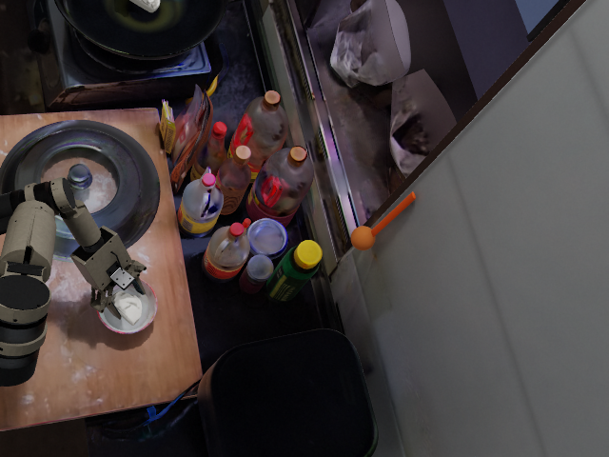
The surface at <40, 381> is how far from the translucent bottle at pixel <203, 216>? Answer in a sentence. I'd say 0.45 meters.
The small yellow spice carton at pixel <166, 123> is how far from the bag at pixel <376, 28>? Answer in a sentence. I'd say 0.51 meters.
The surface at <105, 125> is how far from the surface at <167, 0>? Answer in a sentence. I'd say 0.32 meters.
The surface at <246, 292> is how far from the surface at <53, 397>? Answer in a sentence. I'd say 0.44 meters.
